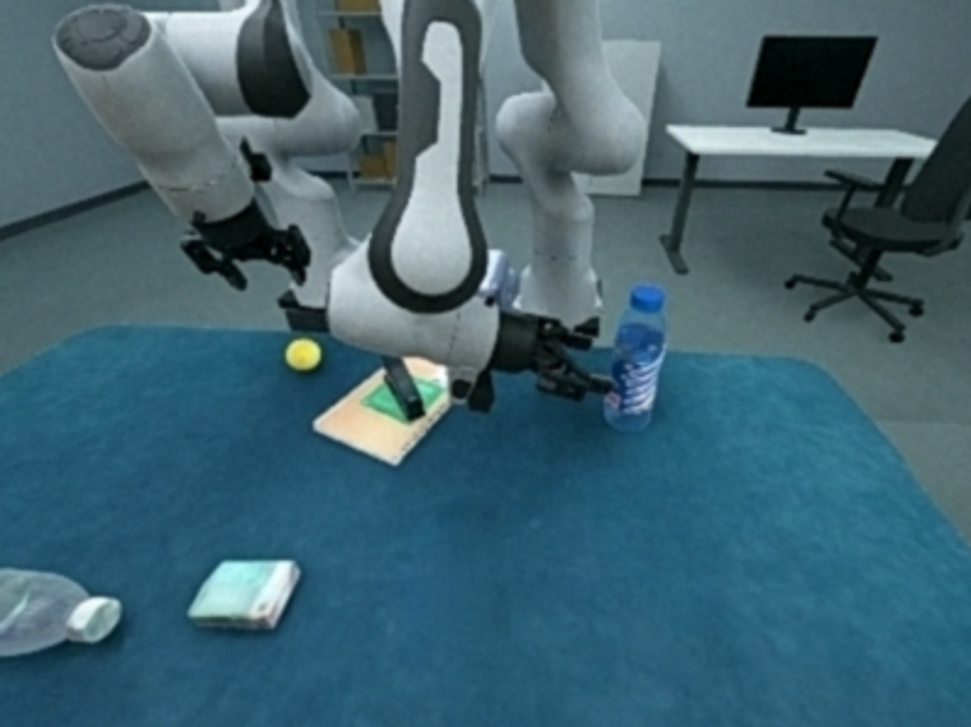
Side to side, the width of the blue bottle @ [629, 365] is about 2.4 inches.
The tan spiral notebook @ [358, 422] appears at a camera distance of 24.6 inches.
Going straight from the blue bottle @ [629, 365] to the tan spiral notebook @ [358, 422] covers 15.6 inches.
